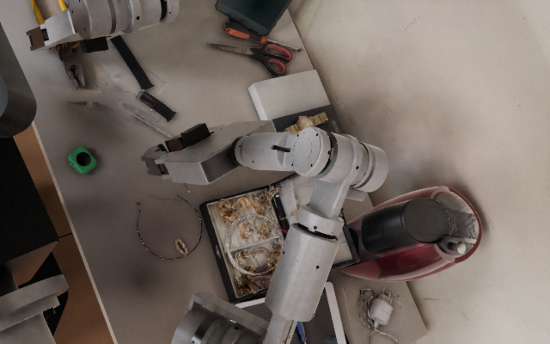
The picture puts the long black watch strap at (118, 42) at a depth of 1.264 metres.
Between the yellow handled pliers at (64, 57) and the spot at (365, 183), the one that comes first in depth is the spot at (365, 183).
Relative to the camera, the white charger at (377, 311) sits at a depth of 1.327 metres.
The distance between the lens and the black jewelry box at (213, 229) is 1.213 metres.
